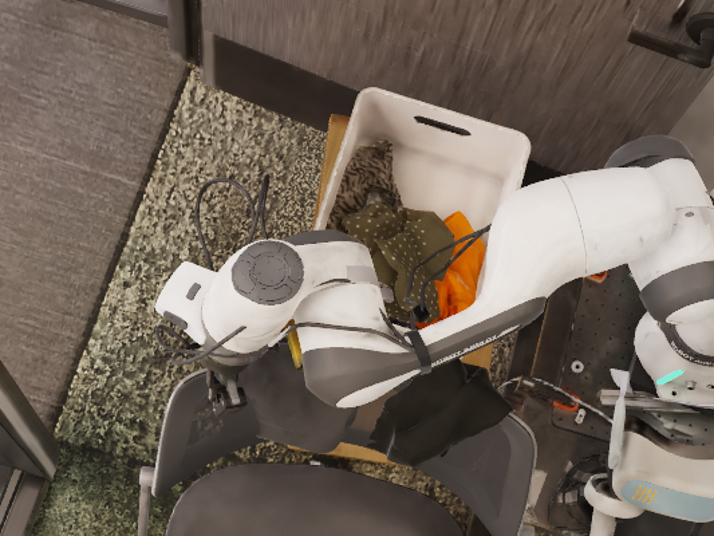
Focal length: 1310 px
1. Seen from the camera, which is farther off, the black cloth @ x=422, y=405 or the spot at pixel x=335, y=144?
The spot at pixel x=335, y=144 sits farther back.
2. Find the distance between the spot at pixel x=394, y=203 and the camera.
Maybe 2.14 metres.
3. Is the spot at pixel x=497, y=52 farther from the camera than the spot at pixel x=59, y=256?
no
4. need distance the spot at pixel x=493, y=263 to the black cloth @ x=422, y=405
That's roughly 0.33 metres.
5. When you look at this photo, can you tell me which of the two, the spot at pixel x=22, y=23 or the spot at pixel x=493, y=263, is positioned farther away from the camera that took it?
That would be the spot at pixel x=22, y=23.
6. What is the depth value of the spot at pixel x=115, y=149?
That's 2.93 metres.
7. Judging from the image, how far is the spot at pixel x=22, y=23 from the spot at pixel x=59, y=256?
I get 0.57 metres.
